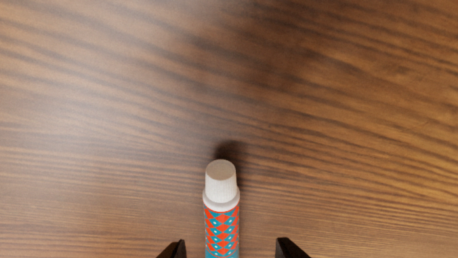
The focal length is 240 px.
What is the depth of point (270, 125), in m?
0.122
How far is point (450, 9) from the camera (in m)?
0.092
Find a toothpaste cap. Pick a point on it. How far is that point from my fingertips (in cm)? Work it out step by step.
Where the fingertips would meet: pixel (229, 253), depth ~ 8.9 cm
Toothpaste cap: pixel (223, 172), depth ~ 12.6 cm
Ahead = object depth - fingertip depth = 12.6 - 8.9 = 3.7 cm
Right of the fingertips ~ -0.3 cm
Down from the fingertips ~ -2.6 cm
Straight-line distance = sqrt(ahead**2 + right**2 + down**2) = sqrt(3.7**2 + (-0.3)**2 + (-2.6)**2) = 4.5 cm
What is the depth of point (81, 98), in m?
0.108
